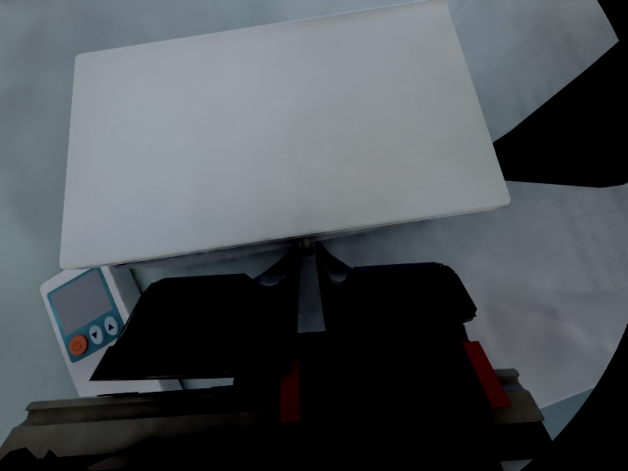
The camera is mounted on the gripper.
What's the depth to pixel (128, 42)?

The scene depth at pixel (128, 42) is 8.4 in.

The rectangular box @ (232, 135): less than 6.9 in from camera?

yes

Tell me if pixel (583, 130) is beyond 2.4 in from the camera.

yes

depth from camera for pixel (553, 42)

Pixel (553, 42) appears at a camera distance of 7.8 in.

